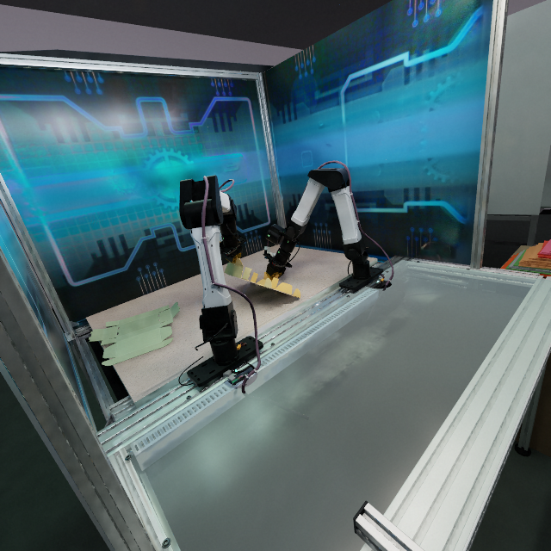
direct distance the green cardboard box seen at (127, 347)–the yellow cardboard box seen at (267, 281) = 494 millimeters.
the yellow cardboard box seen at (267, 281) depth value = 979 millimeters.
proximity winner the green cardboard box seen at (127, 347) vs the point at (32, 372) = The point at (32, 372).
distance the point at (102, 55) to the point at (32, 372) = 1255 millimeters.
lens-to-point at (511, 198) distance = 1754 millimeters.
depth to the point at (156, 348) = 890 millimeters.
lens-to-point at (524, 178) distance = 1679 millimeters.
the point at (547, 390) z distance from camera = 1061 millimeters.
